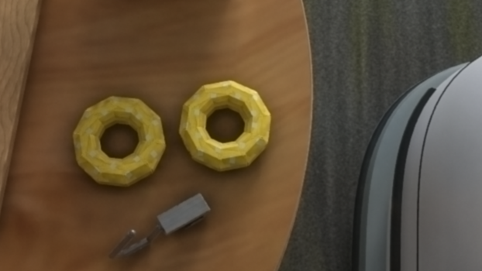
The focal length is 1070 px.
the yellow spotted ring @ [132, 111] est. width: 2.2 inches
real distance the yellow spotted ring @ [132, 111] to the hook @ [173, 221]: 2.9 inches
